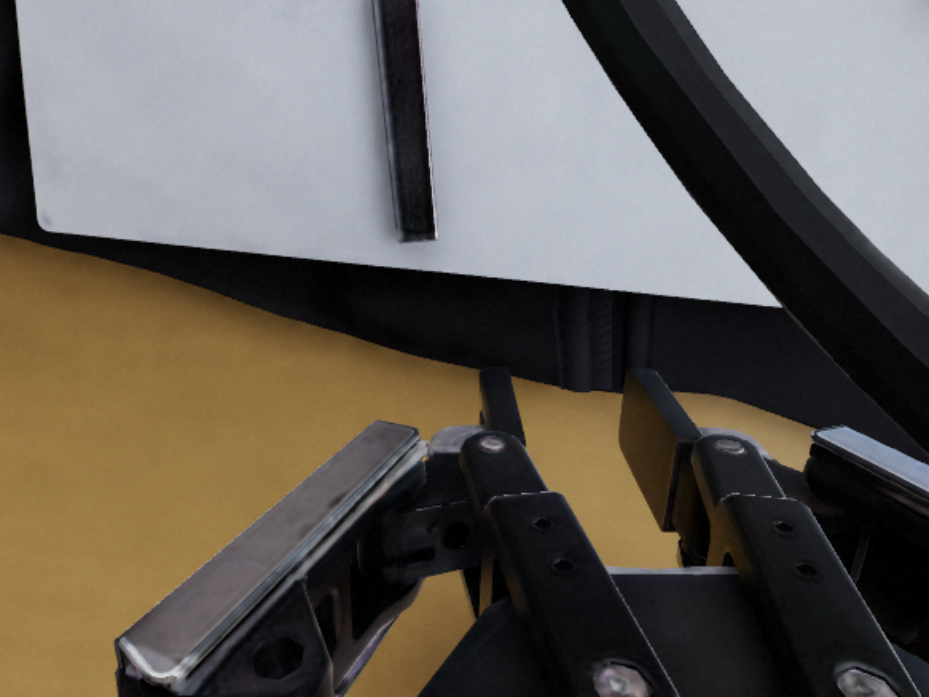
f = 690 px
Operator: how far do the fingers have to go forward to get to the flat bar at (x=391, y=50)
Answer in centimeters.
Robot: 1.2
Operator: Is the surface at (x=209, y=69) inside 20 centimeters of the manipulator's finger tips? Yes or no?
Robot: Yes
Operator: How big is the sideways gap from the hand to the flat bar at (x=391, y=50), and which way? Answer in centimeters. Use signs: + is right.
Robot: -4.2
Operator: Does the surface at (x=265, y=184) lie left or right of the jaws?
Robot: left
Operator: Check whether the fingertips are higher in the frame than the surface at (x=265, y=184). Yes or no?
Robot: No
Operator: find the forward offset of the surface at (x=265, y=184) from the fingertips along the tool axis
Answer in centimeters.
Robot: 1.6
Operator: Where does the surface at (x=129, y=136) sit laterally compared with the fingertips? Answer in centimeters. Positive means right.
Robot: -10.5
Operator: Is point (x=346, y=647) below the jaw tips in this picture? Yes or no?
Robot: Yes
